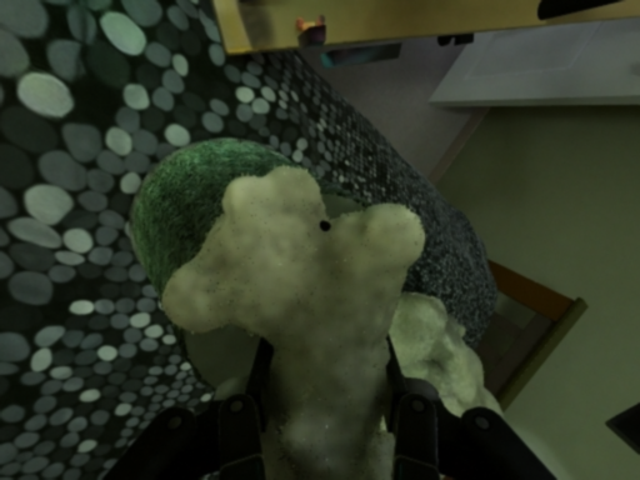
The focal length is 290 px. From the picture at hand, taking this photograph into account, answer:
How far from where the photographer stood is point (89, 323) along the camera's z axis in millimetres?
454

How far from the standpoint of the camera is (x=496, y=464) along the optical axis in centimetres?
8.4

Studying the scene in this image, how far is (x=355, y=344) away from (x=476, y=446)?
46 mm

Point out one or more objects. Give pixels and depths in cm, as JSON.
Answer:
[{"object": "white teddy bear", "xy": [314, 334], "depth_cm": 10.8}]

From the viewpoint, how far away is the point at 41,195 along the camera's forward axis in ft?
1.14

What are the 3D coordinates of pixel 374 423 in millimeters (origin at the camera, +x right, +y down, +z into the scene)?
(22, 73, 118)

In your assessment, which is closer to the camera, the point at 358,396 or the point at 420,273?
the point at 358,396

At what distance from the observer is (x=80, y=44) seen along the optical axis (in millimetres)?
325

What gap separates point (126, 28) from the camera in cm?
35.5

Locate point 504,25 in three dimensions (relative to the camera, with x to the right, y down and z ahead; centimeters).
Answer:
(32.3, -37.6, 51.6)

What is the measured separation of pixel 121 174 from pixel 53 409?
403mm

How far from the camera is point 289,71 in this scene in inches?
20.79

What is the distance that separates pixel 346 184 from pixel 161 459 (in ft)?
1.70

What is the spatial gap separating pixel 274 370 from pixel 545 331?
0.97 meters

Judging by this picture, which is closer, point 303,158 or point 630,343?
point 303,158

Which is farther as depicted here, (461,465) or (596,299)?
(596,299)

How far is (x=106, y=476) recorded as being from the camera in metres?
0.08

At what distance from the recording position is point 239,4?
1.177 feet
